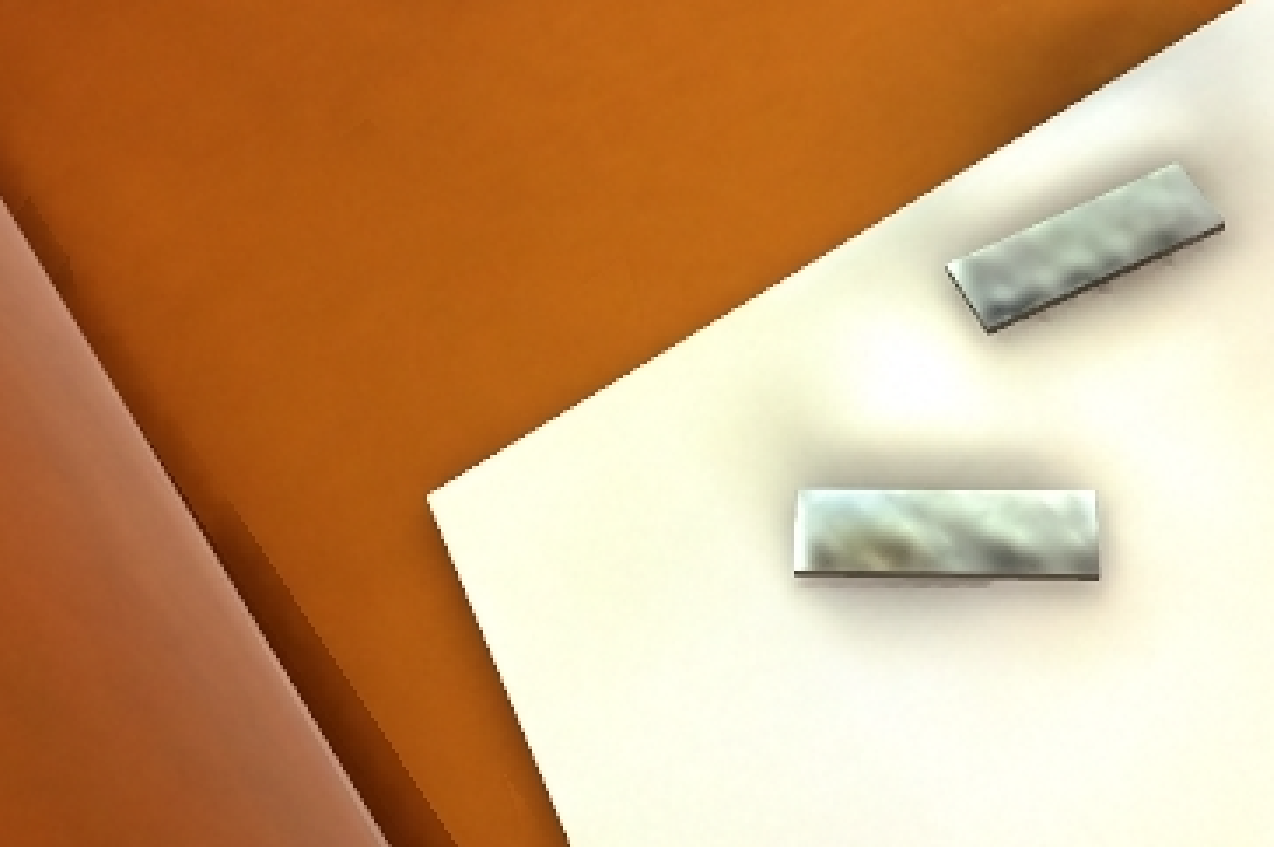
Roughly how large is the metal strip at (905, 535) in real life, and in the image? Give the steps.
Physical size ≈ 6.2 cm
Edge pixels: (795, 535), (1098, 535)
Size in pixels = 1098 - 795 = 303 px
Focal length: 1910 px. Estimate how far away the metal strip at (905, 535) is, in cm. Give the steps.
Distance = focal length · physical size / size in pixels = 1910 · 6.2 / 303 = 39.1 cm
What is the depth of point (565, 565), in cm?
41.1
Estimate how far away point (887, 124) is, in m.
0.471
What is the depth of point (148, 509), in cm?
37.5
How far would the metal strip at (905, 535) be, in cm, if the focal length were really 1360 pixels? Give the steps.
Distance = focal length · physical size / size in pixels = 1360 · 6.2 / 303 = 27.8 cm
